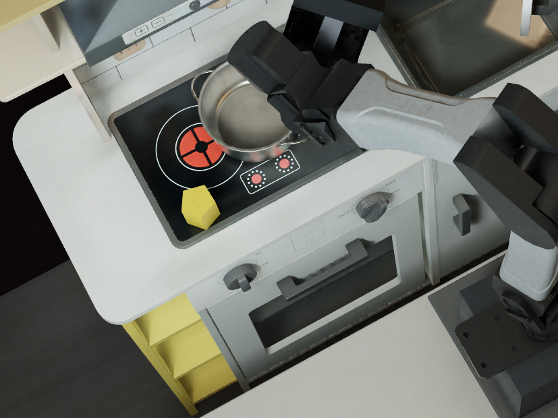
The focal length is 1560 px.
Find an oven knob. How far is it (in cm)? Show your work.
Position in the image: (371, 202)
Opposite edges: (359, 216), (387, 198)
Size in pixels = sqrt((387 - 359)**2 + (216 - 198)**2) = 33 px
Actual size ~ 4.0 cm
Distance = focal length * actual size / size in pixels = 1560 * 4.0 / 33 = 189.1 cm
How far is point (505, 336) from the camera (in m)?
1.739
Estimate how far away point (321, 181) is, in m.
1.816
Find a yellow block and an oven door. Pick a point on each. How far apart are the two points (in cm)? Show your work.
Yellow block: pixel (196, 207), depth ~ 177.1 cm
Oven door: pixel (328, 304), depth ~ 218.0 cm
Gap across the image ~ 19.0 cm
Depth gap = 218.0 - 177.1 = 40.9 cm
Distance = sqrt(gap across the image**2 + depth gap**2) = sqrt(19.0**2 + 40.9**2) = 45.1 cm
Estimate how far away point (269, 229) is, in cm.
180.2
